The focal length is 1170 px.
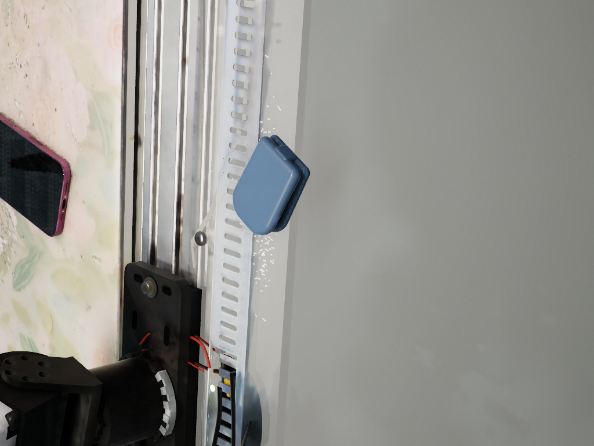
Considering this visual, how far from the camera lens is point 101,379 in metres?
0.86

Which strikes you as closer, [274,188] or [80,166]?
[274,188]

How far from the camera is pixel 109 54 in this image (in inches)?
36.31

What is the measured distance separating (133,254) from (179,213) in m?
0.09

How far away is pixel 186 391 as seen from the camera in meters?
0.89

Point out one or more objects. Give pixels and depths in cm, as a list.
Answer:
- blue clip (276, 185): 77.9 cm

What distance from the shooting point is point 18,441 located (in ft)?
2.64

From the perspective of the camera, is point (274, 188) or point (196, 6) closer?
point (274, 188)

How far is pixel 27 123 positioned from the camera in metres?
1.02

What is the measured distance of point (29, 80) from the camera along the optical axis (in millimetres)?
1009

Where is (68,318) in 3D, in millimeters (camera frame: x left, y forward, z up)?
(199, 1019, -83)

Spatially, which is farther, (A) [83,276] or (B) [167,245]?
(A) [83,276]

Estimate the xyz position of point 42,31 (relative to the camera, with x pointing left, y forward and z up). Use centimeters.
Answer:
(21.4, 98.4, 16.1)

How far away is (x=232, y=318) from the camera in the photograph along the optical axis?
2.811 ft

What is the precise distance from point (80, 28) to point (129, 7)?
6.2 centimetres

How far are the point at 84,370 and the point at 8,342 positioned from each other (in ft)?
0.91

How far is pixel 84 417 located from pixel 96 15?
12.44 inches

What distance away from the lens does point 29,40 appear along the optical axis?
3.279 feet
